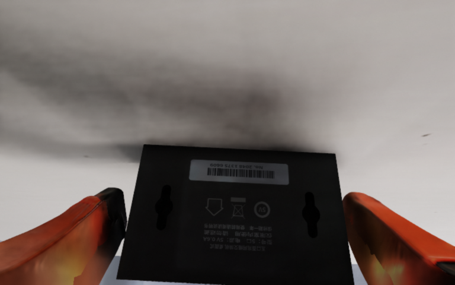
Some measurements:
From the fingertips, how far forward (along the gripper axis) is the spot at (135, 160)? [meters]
0.018 meters
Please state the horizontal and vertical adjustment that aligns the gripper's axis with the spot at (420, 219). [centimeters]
right: 14.3 centimeters / down: 6.3 centimeters
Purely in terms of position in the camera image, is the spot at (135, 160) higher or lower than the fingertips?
higher
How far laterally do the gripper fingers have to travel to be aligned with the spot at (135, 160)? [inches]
left: 1.9 inches
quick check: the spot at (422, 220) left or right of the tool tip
right
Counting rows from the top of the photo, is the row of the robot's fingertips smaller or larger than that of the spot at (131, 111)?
larger
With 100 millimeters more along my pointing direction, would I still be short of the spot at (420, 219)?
no
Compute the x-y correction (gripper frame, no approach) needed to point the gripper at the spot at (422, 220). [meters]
right: 0.146 meters / down: 0.066 meters
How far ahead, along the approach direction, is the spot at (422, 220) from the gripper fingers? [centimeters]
8.1 centimeters
